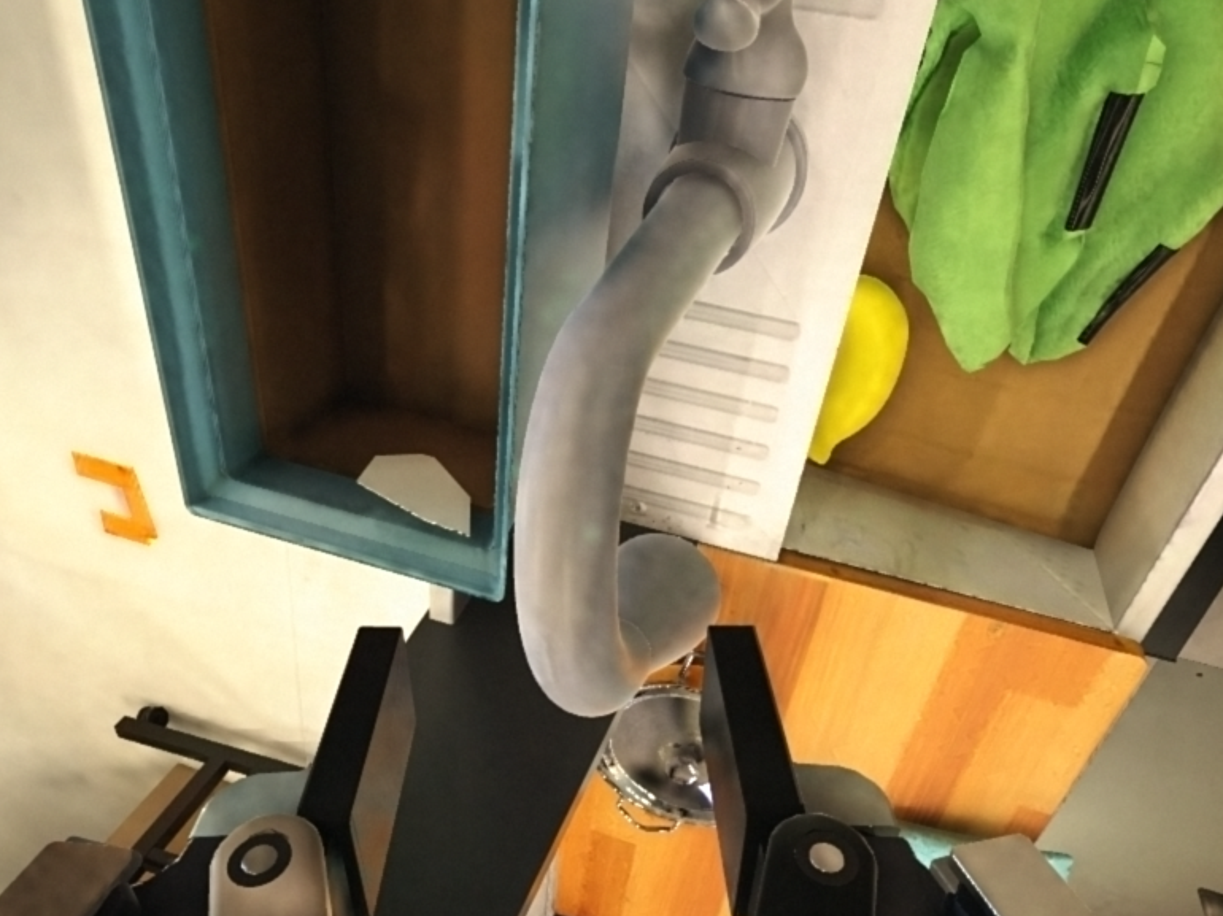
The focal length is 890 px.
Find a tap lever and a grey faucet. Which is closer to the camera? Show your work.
Tap lever: at (750, 32), depth: about 20.9 cm
Grey faucet: at (563, 542), depth: about 15.9 cm
Depths: 15.9 < 20.9
Closer: grey faucet
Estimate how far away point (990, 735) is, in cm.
42.2
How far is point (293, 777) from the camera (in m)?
0.114
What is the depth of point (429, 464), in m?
0.267
